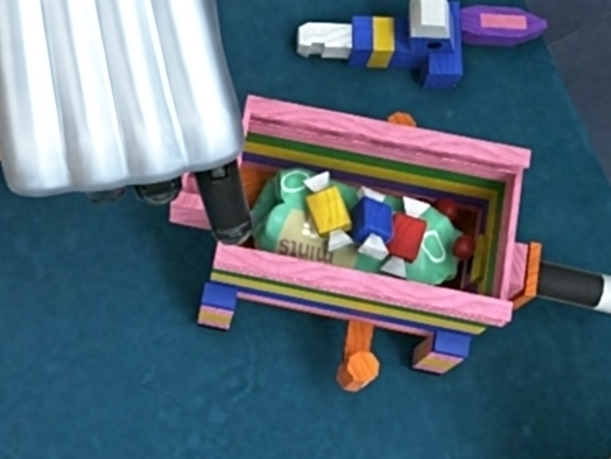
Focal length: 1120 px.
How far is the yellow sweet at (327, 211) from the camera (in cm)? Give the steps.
Physical size ≈ 3.7 cm
Edge pixels: (314, 176), (342, 249)
Apparent size = sqrt((342 - 314)^2 + (249 - 176)^2) = 78 px
Distance from the camera = focal length * physical size / apparent size = 1120 * 3.7 / 78 = 53.1 cm
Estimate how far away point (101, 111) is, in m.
0.358
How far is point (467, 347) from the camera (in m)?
0.529
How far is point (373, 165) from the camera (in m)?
0.533
